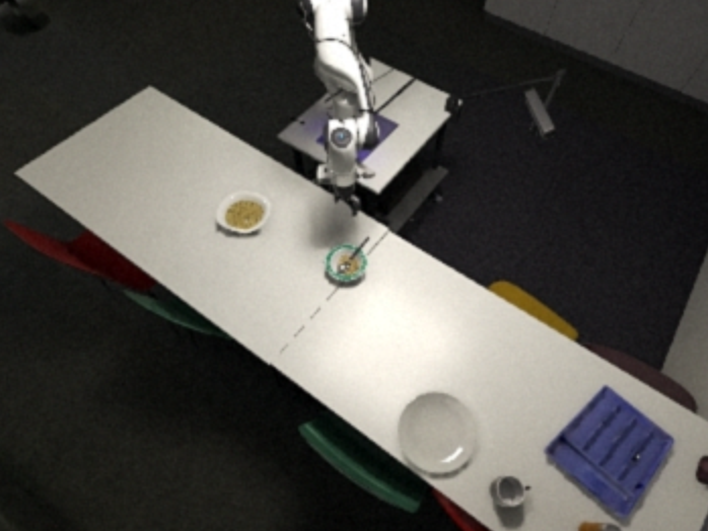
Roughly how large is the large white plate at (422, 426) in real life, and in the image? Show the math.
True size ~ 26.0 cm
Edge pixels: (407, 404), (465, 461)
Apparent size = sqrt((465 - 407)**2 + (461 - 404)**2) = 81 px
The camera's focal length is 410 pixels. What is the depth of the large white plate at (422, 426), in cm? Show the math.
Depth = focal length * true size / apparent size = 410 * 26.0 / 81 = 131.6 cm
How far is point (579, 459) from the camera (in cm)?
136.2
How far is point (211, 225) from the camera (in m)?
1.720
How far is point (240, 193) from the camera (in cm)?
175.6
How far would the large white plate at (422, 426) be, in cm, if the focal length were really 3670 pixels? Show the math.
Depth = focal length * true size / apparent size = 3670 * 26.0 / 81 = 1178.0 cm
